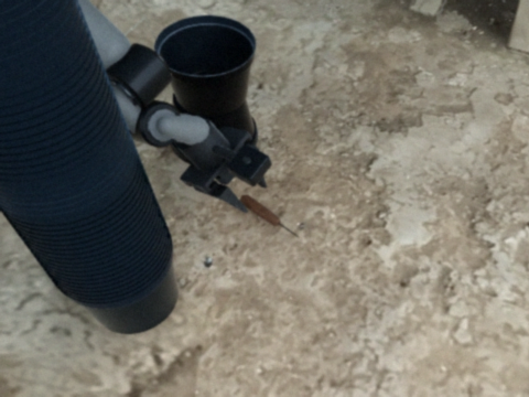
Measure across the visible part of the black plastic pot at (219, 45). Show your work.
Real size ~ 15.8 cm
Edges: (204, 15), (204, 115)
Size in pixels = 115 - 15 = 100 px
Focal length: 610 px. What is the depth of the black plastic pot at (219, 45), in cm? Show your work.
Distance = focal length * real size / size in pixels = 610 * 15.8 / 100 = 96.4 cm
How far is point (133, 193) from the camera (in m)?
0.63
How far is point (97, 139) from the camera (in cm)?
55.4
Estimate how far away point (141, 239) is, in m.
0.67
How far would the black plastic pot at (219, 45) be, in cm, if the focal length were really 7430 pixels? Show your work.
Distance = focal length * real size / size in pixels = 7430 * 15.8 / 100 = 1173.9 cm
